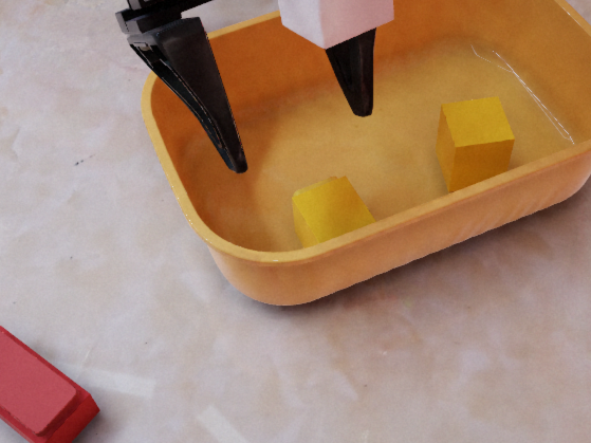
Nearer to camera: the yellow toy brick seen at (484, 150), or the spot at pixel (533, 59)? The yellow toy brick seen at (484, 150).
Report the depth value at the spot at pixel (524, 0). 48.2 cm.
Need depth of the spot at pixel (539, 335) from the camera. 41.0 cm.
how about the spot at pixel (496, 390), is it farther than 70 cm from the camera No.
